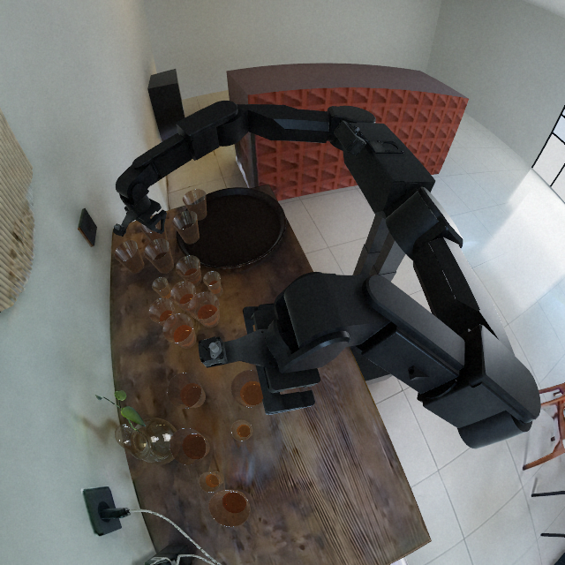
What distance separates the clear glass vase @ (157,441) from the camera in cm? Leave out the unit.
44.9
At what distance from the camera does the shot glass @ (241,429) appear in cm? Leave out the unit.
52.7
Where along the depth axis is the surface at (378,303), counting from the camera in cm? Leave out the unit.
25.5
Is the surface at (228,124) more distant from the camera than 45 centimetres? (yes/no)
yes
